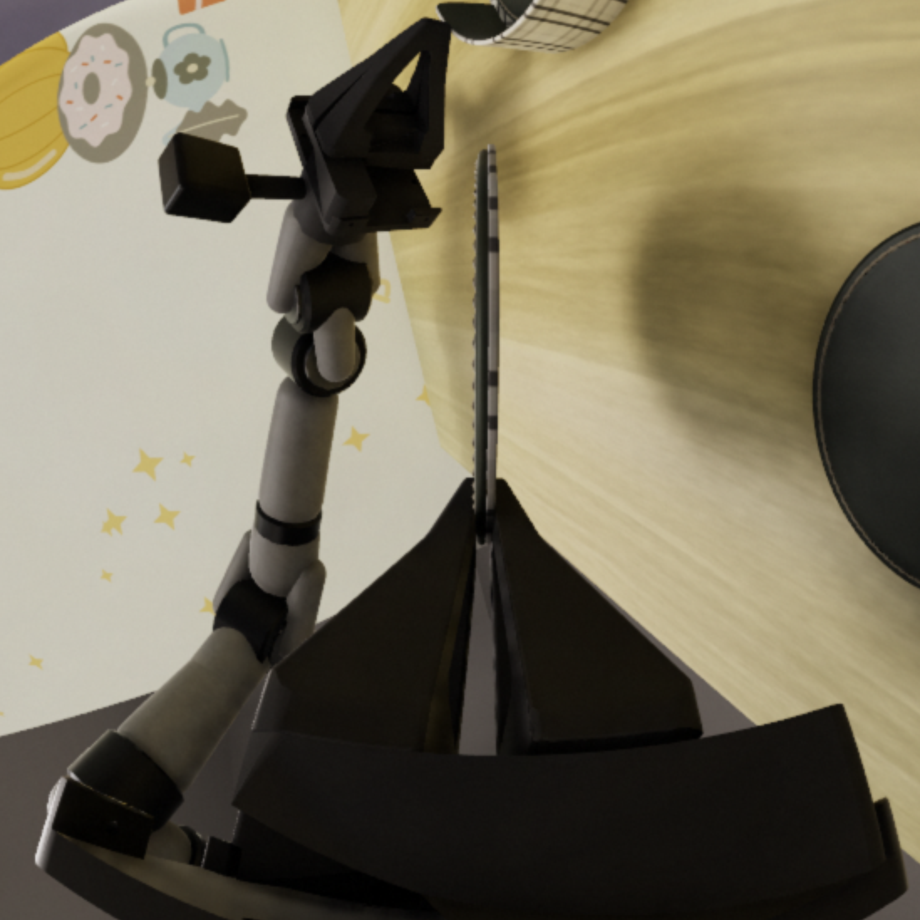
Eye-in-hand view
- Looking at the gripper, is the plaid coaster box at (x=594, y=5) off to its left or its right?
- Right.
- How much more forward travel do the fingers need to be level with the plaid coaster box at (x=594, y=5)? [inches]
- 3.5 inches.
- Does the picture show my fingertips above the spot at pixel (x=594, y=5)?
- No.
